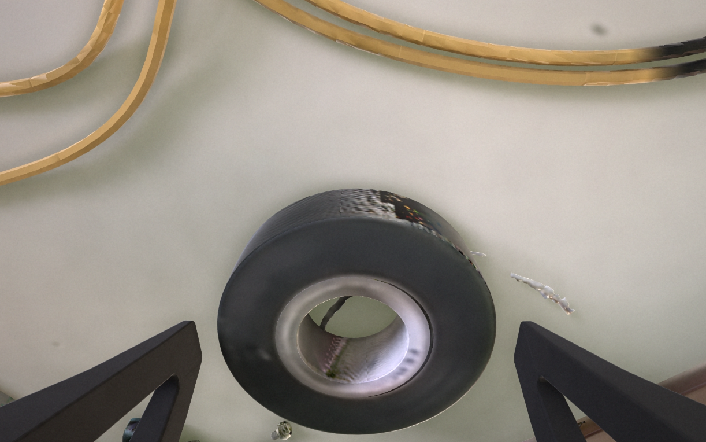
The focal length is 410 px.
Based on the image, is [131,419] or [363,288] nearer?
[363,288]

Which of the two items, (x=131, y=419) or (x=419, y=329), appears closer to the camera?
(x=419, y=329)

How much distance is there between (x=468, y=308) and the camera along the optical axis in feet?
0.353

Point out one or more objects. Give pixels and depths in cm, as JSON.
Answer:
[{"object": "black tape roll", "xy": [421, 249], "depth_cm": 10.0}]

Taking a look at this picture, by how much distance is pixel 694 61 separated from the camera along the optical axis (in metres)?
0.097

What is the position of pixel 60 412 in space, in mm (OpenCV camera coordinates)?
(-47, 30, 65)

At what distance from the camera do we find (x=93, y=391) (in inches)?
2.85

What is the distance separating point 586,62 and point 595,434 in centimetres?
12.8

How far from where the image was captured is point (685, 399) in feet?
0.222

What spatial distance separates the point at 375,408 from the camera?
0.407 ft

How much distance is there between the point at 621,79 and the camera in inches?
3.84

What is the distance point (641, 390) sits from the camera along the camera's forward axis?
7.1cm

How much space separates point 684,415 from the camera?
6.3 cm

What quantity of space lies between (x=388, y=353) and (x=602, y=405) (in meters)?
0.060

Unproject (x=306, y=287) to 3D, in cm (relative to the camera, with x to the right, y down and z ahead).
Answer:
(-1.2, 1.7, 10.5)

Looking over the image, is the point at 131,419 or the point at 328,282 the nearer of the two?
the point at 328,282

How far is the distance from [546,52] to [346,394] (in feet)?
0.344

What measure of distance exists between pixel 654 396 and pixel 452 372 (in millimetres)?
55
